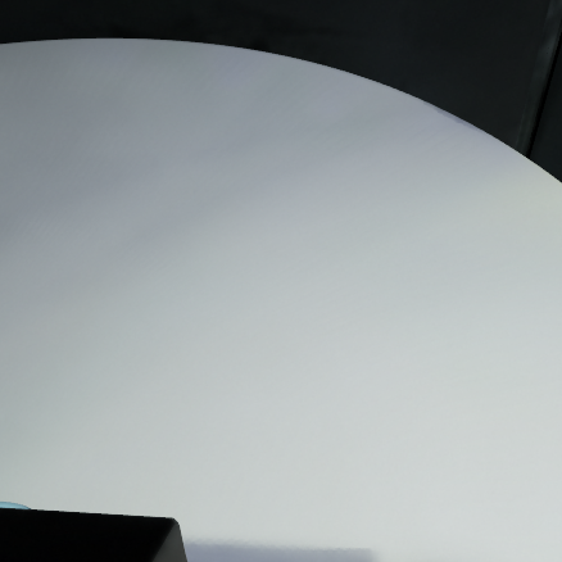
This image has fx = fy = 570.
Point [404, 547] appears at a camera distance of 0.24 metres.
As far as I can tell, point [312, 246] is 0.37 metres from the camera.
Looking through the camera, point [51, 246] is about 0.39 metres away.
Point [513, 434] appears at a camera distance of 0.26 metres.
